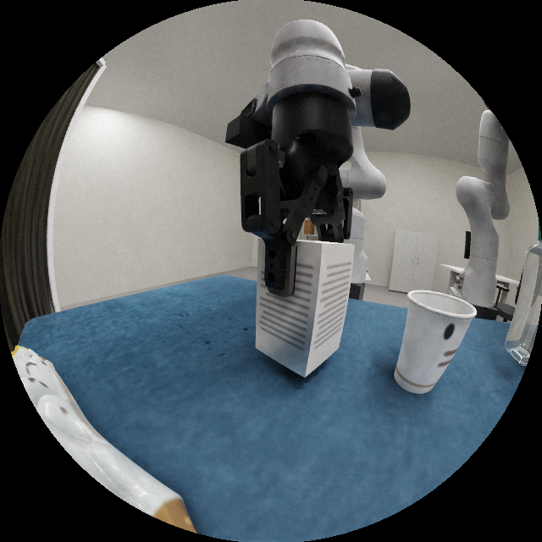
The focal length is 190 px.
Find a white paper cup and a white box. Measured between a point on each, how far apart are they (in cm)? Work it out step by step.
White paper cup: pixel (420, 365), depth ≈ 11.2 cm
White box: pixel (318, 304), depth ≈ 12.6 cm
Difference in the image plane ≈ 11.4 cm
Depth difference = 12.6 - 11.2 = 1.4 cm
Distance = sqrt(difference in the image plane^2 + depth difference^2) = sqrt(11.4^2 + 1.4^2) = 11.5 cm
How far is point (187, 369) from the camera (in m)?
0.158
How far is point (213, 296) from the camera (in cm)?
38.2
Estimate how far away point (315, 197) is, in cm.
12.6
